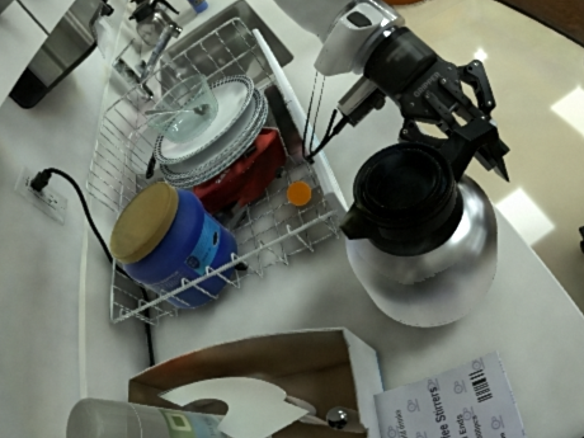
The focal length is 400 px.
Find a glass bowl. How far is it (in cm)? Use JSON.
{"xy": [191, 95], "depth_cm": 85.0}
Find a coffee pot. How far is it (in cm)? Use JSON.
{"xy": [419, 221], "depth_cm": 31.4}
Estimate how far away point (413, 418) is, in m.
0.356
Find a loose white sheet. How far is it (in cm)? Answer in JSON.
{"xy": [260, 400], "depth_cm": 40.4}
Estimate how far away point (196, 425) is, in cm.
38.3
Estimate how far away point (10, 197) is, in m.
0.542
